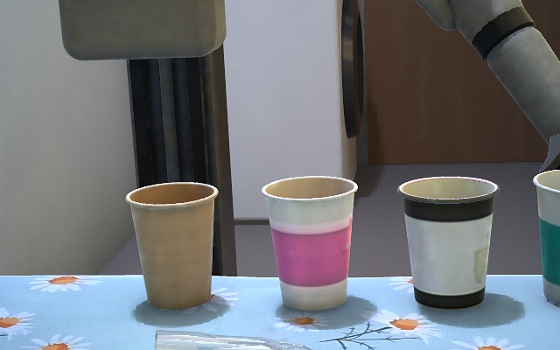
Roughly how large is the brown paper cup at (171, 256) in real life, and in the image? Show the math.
Actual size: about 10.9 cm
Edges: (171, 183), (171, 309)
Size in the image = 309 - 183 = 126 px
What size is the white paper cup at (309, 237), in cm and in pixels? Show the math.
Actual size: about 11.2 cm
Edges: (309, 176), (309, 310)
Size in the image = 310 - 176 = 134 px
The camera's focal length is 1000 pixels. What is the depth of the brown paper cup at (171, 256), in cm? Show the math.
Depth = focal length * actual size / size in the image = 1000 * 10.9 / 126 = 86.5 cm
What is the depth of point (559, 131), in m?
0.982
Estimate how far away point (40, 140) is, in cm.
215.3
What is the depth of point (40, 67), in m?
2.159
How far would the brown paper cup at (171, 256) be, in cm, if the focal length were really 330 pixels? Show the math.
Depth = focal length * actual size / size in the image = 330 * 10.9 / 126 = 28.5 cm
